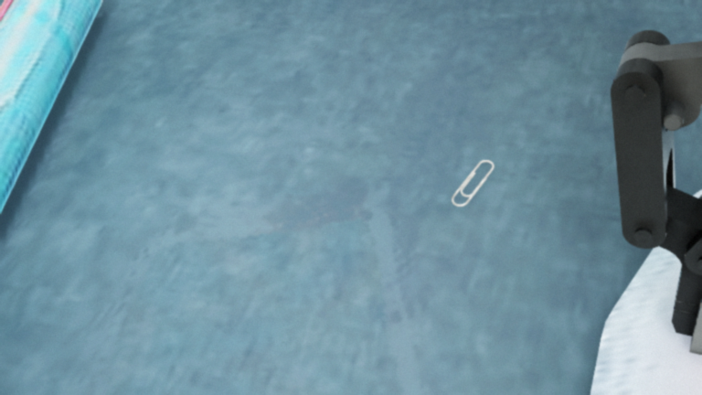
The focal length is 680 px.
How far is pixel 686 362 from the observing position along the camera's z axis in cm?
22.5

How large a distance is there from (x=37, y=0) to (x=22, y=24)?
0.064ft

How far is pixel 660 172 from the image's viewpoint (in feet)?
0.614

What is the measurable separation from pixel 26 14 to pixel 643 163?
314mm

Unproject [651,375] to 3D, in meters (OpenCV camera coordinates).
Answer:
(0.100, 0.059, 0.227)

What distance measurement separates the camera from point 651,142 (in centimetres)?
18.3

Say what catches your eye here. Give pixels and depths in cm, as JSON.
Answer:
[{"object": "paper clip", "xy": [462, 186], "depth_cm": 29.8}]

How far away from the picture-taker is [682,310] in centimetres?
22.0

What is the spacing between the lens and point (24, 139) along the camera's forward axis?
33.2 centimetres

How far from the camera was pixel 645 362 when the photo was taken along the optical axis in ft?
0.758

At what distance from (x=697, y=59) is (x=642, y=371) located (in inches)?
4.34

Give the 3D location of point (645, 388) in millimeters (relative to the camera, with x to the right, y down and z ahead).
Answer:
(98, 63, 225)

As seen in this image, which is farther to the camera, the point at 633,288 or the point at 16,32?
the point at 16,32

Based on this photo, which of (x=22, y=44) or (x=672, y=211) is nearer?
(x=672, y=211)

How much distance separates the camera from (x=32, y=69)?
0.343 m

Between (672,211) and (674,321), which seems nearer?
(672,211)

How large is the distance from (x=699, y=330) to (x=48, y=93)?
12.37 inches

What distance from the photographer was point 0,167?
31.5cm
